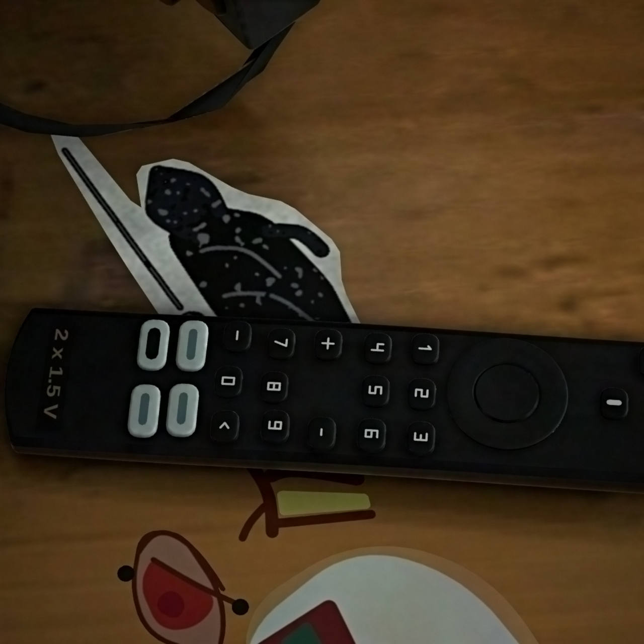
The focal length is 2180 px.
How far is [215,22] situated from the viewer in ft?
1.862

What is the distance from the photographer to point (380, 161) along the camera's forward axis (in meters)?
0.548

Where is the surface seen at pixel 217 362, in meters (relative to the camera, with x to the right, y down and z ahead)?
(-0.024, 0.009, 0.504)

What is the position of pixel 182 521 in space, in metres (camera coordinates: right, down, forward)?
(-0.032, 0.046, 0.501)

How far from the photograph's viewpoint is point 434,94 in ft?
1.831

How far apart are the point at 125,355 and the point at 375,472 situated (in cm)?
6.4

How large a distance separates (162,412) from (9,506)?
42 mm

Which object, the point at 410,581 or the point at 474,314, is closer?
the point at 410,581

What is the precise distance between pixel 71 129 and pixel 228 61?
0.214 ft

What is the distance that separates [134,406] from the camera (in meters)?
0.498

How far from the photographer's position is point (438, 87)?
1.835 ft

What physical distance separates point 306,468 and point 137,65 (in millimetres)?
126

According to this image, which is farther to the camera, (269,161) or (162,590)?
(269,161)

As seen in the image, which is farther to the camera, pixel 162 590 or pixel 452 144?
pixel 452 144

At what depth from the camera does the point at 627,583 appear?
496 mm

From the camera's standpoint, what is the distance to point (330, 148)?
0.550 metres

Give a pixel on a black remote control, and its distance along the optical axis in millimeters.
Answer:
[541, 423], 495 millimeters

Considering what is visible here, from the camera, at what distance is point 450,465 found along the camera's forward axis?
1.616ft
